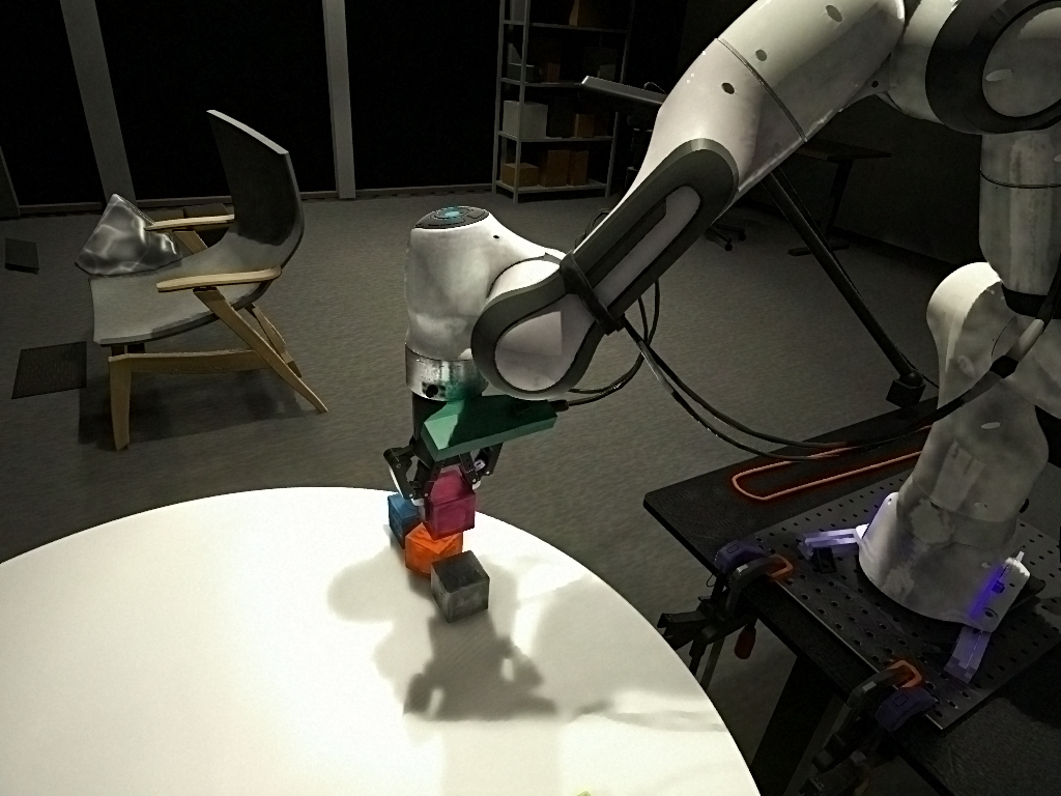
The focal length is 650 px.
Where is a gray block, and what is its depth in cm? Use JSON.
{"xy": [450, 573], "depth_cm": 77.8}
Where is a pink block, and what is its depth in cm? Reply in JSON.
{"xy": [449, 500], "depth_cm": 74.1}
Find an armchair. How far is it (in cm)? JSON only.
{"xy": [269, 217], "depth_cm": 236.7}
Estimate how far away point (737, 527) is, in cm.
94.1
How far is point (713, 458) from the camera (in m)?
2.46
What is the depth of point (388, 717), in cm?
66.9
